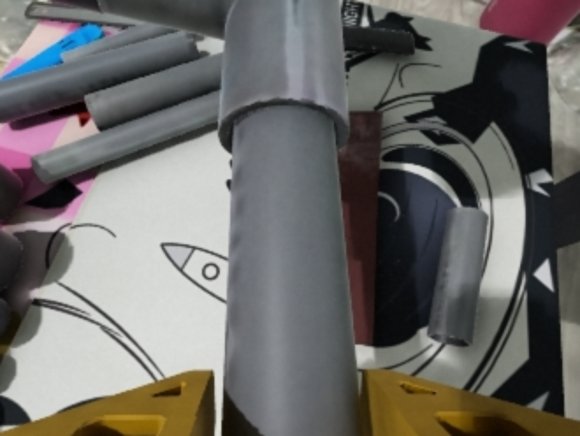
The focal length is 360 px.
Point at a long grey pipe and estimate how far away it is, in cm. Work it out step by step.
Pixel: (297, 326)
Edges: (223, 376), (358, 376)
Size in pixels = 358 - 223 = 135 px
Physical size ≈ 2.4 cm
Depth = focal length · physical size / size in pixels = 360 · 2.4 / 135 = 6.4 cm
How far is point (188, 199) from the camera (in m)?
0.24
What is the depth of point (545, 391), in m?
0.20
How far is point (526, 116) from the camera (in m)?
0.27
